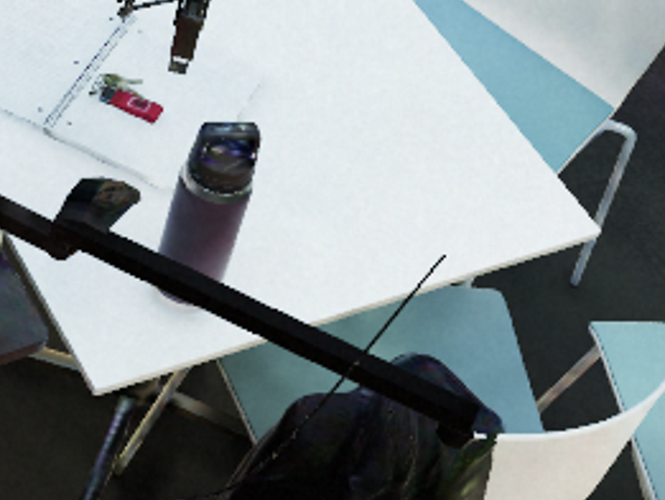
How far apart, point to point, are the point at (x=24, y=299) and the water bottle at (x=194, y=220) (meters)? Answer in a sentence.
Measured in 3D, the distance from the point at (x=24, y=299) to the water bottle at (x=194, y=220) is 0.21 meters.

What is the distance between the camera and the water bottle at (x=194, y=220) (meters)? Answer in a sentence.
The water bottle at (x=194, y=220) sits 2.00 meters from the camera.

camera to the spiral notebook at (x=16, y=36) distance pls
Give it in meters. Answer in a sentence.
The camera depth at the spiral notebook at (x=16, y=36) is 2.35 meters.

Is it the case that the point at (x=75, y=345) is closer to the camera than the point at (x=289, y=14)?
yes

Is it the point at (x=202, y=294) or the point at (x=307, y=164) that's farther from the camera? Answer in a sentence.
Comparing the point at (x=307, y=164) and the point at (x=202, y=294), the more distant object is the point at (x=307, y=164).

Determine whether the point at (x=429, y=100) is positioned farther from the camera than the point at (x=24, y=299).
yes

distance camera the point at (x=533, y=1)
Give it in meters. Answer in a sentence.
The camera depth at the point at (x=533, y=1) is 3.04 meters.

